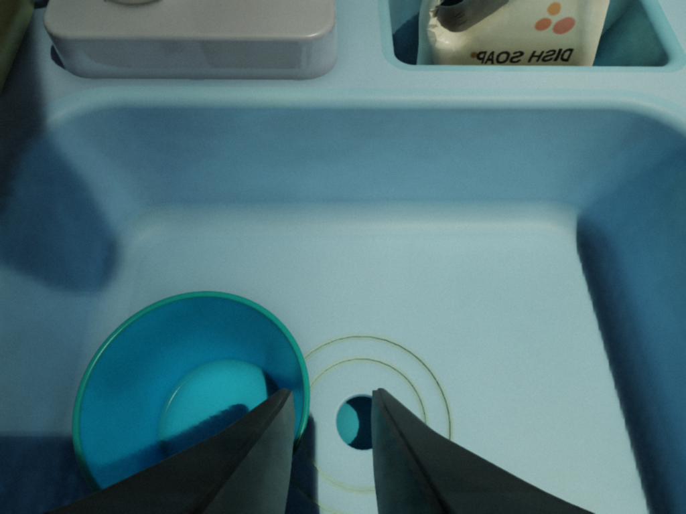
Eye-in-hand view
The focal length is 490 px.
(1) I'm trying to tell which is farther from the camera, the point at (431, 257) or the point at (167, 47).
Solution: The point at (431, 257).
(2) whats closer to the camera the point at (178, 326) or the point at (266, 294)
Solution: The point at (178, 326).
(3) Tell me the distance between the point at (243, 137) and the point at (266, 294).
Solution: 5.8 cm.
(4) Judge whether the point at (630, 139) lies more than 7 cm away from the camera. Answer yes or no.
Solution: Yes.
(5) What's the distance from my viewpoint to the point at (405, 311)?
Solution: 18.1 cm.
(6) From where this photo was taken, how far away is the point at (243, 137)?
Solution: 15.8 cm.
